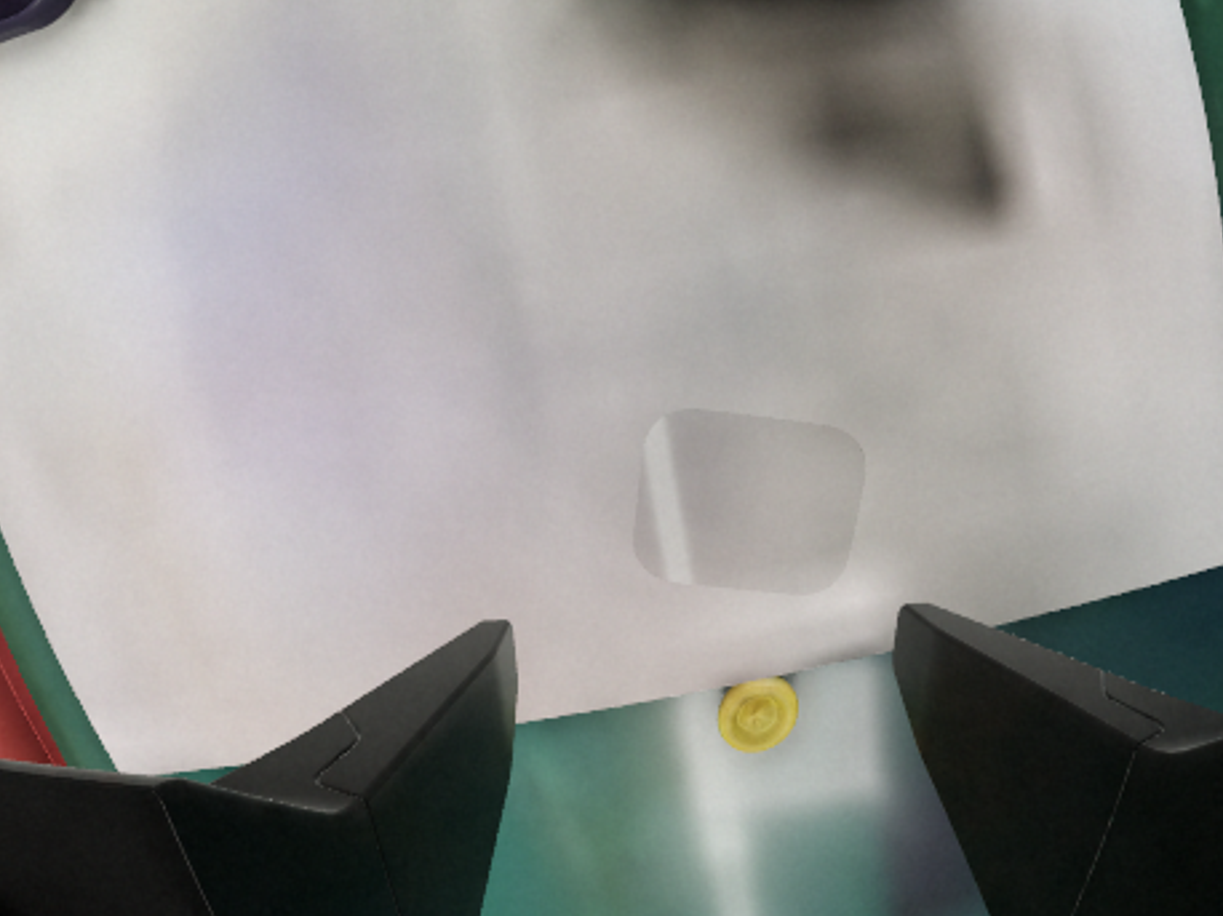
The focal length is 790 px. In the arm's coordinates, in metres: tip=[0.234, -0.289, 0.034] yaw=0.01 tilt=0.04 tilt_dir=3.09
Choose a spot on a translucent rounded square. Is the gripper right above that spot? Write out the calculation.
Translucent rounded square: at (730, 474)
Spot straight below the gripper: (692, 528)
Gap right in the image ≈ 0.007 m
Gap up in the image ≈ 0.012 m
Image right, in the arm's axes = (cos(yaw), sin(yaw)) = (cos(0.01), sin(0.01)) = (1.000, 0.010)
Image up, in the arm's axes = (-sin(yaw), cos(yaw)) = (-0.010, 1.000)
Move = gap right × image right + gap up × image up = 0.007 × (1.000, 0.010) + 0.012 × (-0.010, 1.000) = (0.007, 0.012) m
Target = tip + move = (0.234, -0.289) + (0.007, 0.012) = (0.241, -0.277) m
Length of the move = √(0.007² + 0.012²) = 0.014 m
Lined up (within 0.02 m)? 0.014 < 0.02, so yes
